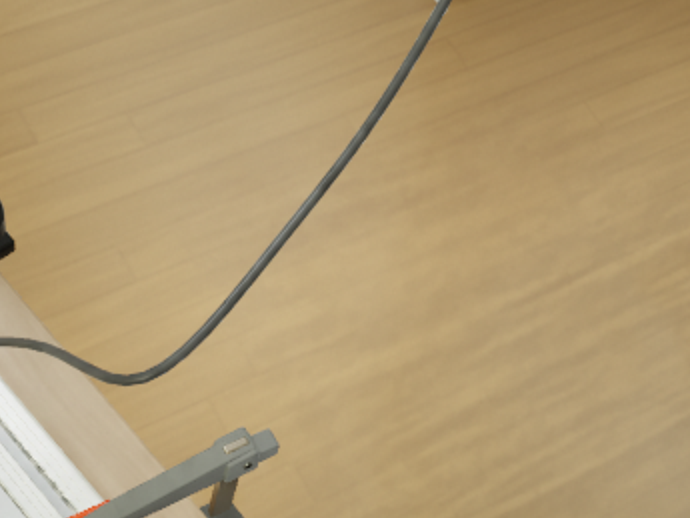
(1) At what distance from the camera does point column 549, row 465 appear (meters)? No need to be exact. Leave out the unit.
Solution: 1.7
(2) distance camera point column 505, row 447
In meters, please. No need to be exact. Leave out the unit.
Solution: 1.8
(3) Determine the distance from point column 505, row 447 to point column 311, row 435. In meters, please. No need to be exact. Leave out the unit.
Solution: 0.2
(4) Compute the norm of the vector from point column 659, row 15 to point column 255, row 327. In meters, please. No need to be exact. Leave out the unit.
Solution: 0.8
(5) What's the z-distance of point column 99, row 161 from the camera (meters)? No need to be exact. Leave out the unit.
Solution: 1.9
(6) what depth is point column 311, row 435 at
In meters, please. No need to be exact. Leave out the unit.
Solution: 1.7
(7) Now find how far point column 19, row 355 is from point column 549, row 465. In meters, please. No need to be exact. Leave out the unit.
Solution: 1.0
